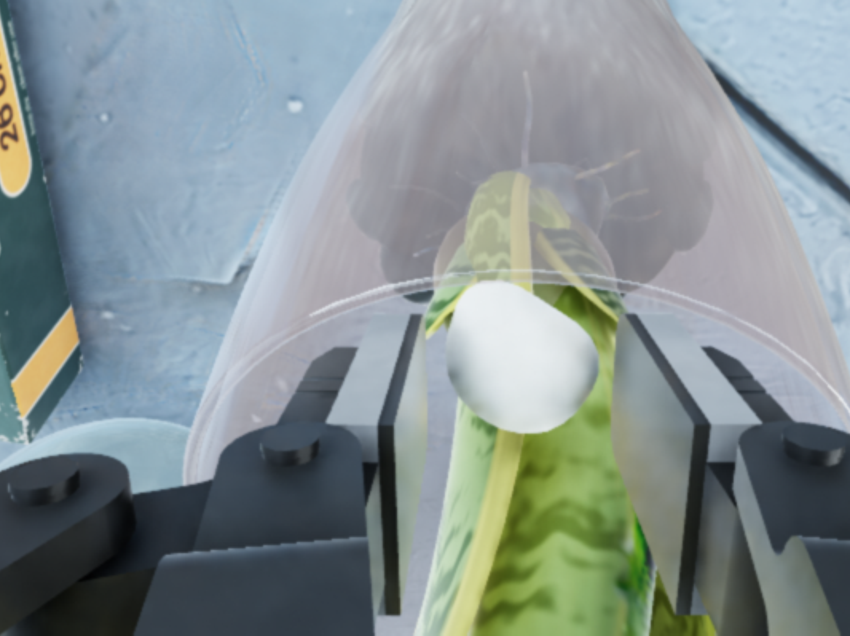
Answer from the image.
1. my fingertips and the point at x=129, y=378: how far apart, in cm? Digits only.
31.9
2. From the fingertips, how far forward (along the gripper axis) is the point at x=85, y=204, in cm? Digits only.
21.7
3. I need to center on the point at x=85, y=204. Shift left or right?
left
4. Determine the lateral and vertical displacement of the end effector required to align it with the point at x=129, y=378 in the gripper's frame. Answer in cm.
left 17.0 / down 10.5
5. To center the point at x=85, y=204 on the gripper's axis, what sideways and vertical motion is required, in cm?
left 16.2 / down 1.5
